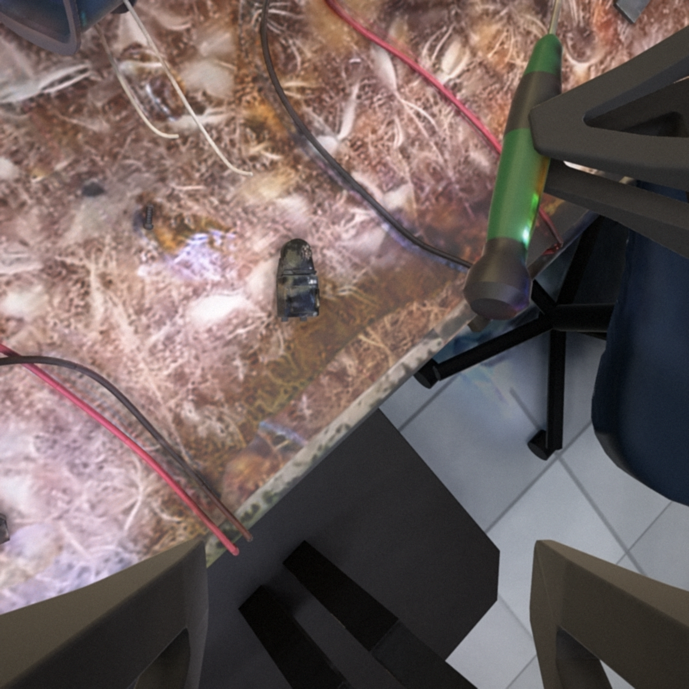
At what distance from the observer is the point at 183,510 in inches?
15.93

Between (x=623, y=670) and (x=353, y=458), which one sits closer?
(x=623, y=670)

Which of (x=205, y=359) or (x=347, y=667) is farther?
(x=347, y=667)

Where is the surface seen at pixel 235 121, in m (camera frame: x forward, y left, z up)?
(0.409, 0.056, 0.116)

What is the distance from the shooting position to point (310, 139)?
418mm

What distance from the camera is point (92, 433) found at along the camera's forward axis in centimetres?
38.8

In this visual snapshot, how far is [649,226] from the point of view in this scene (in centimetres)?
25.3

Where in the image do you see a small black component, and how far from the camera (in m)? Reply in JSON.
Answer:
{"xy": [296, 300], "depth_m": 0.406}

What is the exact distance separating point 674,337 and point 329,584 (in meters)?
0.578

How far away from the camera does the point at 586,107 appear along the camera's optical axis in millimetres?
236

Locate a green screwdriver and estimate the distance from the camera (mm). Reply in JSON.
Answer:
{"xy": [512, 219], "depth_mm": 229}

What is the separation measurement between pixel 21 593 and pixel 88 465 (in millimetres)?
67

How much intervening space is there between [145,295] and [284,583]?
0.928 metres

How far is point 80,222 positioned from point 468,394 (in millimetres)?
1316

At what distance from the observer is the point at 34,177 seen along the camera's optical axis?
37.5cm

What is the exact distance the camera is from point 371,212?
1.435 feet

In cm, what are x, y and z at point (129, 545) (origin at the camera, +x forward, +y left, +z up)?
(39.6, 10.8, -10.1)

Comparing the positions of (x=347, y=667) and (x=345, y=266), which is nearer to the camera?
(x=345, y=266)

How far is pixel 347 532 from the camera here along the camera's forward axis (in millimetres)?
1269
